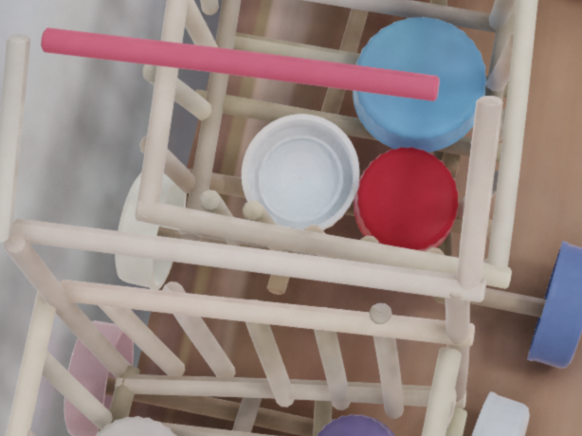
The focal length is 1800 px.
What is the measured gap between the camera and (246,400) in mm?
452

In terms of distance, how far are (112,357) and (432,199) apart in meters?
0.088

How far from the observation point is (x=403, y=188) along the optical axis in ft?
1.456

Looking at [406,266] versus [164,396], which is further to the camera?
[164,396]

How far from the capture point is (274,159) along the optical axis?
45.8 cm

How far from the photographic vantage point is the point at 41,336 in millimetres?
386

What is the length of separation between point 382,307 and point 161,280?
0.382ft

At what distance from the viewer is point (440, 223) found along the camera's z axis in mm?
443

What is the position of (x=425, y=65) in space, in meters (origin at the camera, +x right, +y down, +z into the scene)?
(0.033, -0.038, 0.449)

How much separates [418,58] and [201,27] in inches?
2.22

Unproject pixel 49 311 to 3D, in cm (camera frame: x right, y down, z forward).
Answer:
(-5.2, 2.0, 38.9)

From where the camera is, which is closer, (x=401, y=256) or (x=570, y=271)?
(x=401, y=256)

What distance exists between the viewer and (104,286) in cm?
38.9

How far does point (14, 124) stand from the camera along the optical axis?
35.0 centimetres

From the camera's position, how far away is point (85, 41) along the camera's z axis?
0.341 m

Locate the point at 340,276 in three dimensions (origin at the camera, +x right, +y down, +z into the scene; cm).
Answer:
(1.0, 1.1, 35.2)

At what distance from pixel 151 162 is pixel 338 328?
5.7 cm

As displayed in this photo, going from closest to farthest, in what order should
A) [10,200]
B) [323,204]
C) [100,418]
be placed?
[10,200], [100,418], [323,204]

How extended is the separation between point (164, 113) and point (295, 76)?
72 mm

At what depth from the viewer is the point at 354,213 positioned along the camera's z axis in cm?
45.7

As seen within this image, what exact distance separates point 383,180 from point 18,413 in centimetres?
11.4

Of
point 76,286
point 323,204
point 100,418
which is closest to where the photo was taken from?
point 76,286
